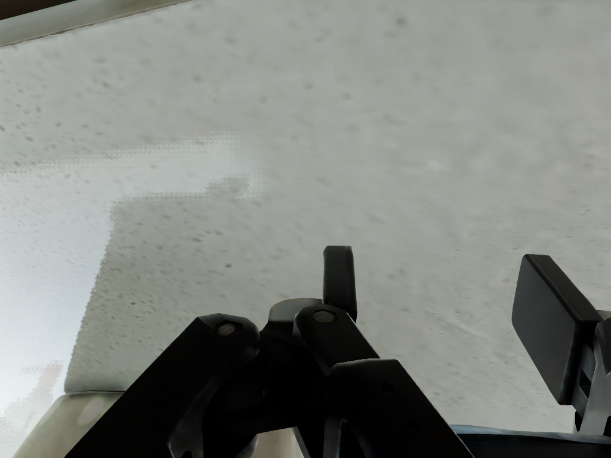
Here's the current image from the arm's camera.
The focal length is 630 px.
Q1. Tell me the distance from the viewpoint to the point at x=213, y=43.
A1. 25.5 centimeters

Q2. Tell me the distance from the viewpoint to the point at x=588, y=279.
A2. 31.0 centimeters

Q3. Tell me the distance from the viewpoint to the point at x=267, y=220.
A3. 32.2 centimeters

Q4. How far do I shift left or right to line up with the point at x=588, y=279?
A4. 10.4 centimeters to the right

Q5. The point at x=213, y=43 - right of the hand or not?
A5. no

